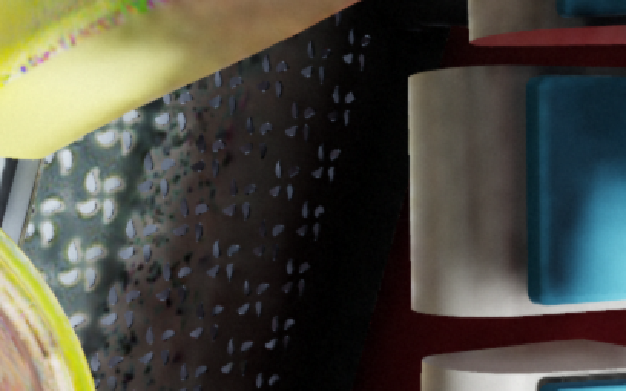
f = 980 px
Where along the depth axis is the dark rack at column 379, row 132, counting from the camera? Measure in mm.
516 millimetres
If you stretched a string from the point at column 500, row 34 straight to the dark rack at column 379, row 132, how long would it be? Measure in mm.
399 millimetres
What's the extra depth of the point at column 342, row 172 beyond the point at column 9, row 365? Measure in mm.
256 millimetres
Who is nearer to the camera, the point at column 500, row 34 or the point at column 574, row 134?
The point at column 574, row 134
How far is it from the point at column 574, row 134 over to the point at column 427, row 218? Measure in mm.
16 millimetres
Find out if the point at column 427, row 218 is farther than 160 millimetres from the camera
Nope
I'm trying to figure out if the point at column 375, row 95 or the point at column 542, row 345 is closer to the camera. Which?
The point at column 542, row 345
